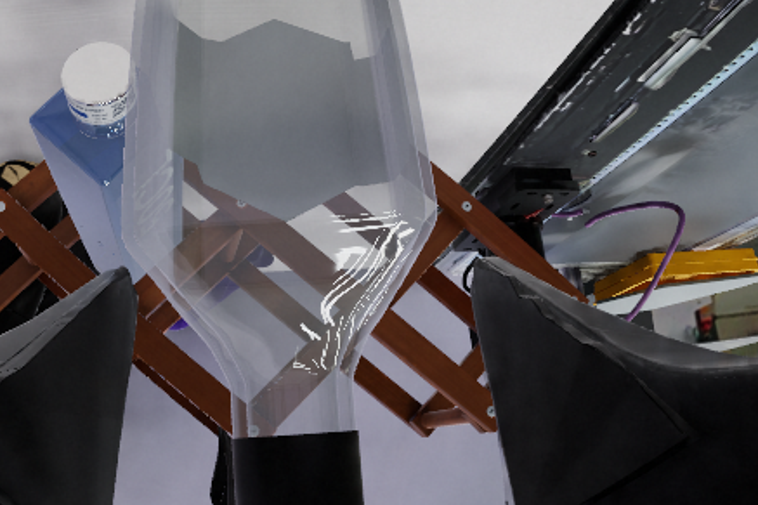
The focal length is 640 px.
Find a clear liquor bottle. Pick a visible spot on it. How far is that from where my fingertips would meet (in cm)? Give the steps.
Where the fingertips would meet: at (300, 253), depth ≈ 14.6 cm
Clear liquor bottle: at (236, 104), depth ≈ 12.7 cm
Ahead = object depth - fingertip depth = 12.7 - 14.6 = -1.9 cm
Right of the fingertips ≈ -1.3 cm
Down from the fingertips ≈ -3.0 cm
Total distance = sqrt(ahead^2 + right^2 + down^2) = sqrt((-1.9)^2 + (-1.3)^2 + (-3.0)^2) = 3.8 cm
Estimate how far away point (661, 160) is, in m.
0.57
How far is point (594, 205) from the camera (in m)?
0.69
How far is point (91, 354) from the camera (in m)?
0.12
